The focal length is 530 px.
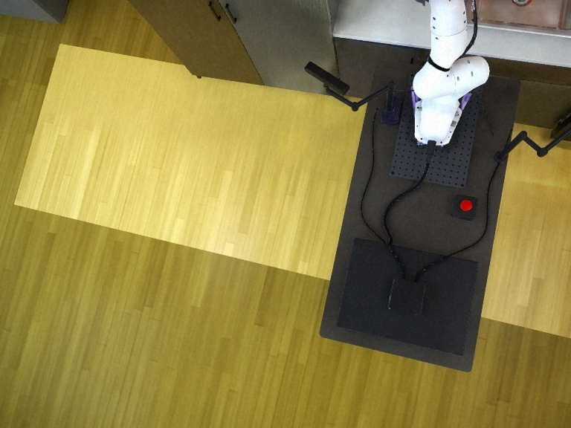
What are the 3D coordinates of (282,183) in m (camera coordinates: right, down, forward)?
(-0.015, -0.183, 3.122)

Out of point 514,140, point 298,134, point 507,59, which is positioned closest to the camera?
point 514,140

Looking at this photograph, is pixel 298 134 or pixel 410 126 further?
pixel 298 134

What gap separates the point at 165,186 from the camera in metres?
3.234

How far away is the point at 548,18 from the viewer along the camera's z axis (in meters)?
2.252

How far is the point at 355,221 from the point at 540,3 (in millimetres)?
1245

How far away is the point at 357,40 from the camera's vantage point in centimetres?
228.8

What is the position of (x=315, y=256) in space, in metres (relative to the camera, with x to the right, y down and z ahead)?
(0.174, 0.247, 3.036)

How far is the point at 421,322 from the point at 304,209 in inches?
49.14

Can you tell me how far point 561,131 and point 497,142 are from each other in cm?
79.2

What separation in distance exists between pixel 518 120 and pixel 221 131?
168.8 cm

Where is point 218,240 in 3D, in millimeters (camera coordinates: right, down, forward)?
(-397, 157, 3138)

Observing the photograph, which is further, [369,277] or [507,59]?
[507,59]

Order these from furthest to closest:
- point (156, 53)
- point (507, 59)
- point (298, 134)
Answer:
point (156, 53)
point (298, 134)
point (507, 59)

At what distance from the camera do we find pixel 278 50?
2.545 m

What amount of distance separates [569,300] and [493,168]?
1.150 m

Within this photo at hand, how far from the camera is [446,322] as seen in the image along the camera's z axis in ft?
6.458

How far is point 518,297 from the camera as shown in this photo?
111.73 inches

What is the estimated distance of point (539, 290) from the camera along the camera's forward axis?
111.28 inches

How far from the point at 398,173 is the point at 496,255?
1.072m

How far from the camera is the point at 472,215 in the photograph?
6.765 ft

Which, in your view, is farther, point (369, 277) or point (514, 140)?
point (369, 277)

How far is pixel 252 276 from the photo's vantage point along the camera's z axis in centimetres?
307.8
